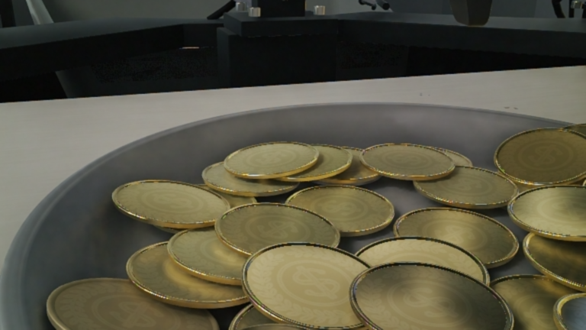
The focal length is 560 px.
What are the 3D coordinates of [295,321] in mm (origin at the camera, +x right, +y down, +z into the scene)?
(1, 31, 110)

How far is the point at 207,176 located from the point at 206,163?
1.4 cm

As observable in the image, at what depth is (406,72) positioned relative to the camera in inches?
21.25

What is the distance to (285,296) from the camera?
11.8cm

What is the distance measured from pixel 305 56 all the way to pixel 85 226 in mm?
309

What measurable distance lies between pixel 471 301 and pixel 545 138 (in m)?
0.106

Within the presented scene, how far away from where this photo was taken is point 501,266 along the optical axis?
0.145m

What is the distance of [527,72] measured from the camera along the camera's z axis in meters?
0.389

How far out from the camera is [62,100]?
0.303 metres

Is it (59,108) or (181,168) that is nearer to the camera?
(181,168)

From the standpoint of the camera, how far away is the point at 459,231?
158 mm

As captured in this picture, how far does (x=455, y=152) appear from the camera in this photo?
223 mm

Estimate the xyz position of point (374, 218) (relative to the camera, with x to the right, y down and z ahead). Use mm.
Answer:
(24, 16, 165)

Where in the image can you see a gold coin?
[564, 218]

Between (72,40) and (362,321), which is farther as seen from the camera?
(72,40)

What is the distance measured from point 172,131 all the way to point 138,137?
5.7 centimetres

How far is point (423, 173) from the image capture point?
188 mm

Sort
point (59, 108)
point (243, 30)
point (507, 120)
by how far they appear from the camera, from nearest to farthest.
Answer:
point (507, 120) → point (59, 108) → point (243, 30)
